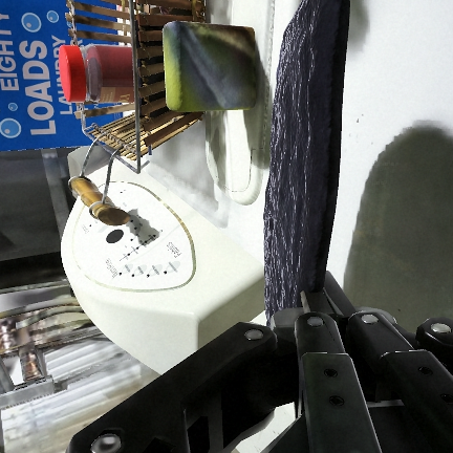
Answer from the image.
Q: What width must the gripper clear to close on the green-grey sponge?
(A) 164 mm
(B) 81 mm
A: (B)
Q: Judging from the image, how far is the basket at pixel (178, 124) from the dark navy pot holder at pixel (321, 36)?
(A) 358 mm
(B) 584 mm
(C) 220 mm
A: (A)
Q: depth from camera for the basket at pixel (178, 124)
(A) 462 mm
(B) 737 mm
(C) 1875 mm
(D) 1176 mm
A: (A)
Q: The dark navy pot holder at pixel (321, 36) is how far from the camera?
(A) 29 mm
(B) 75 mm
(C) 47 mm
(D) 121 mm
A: (D)
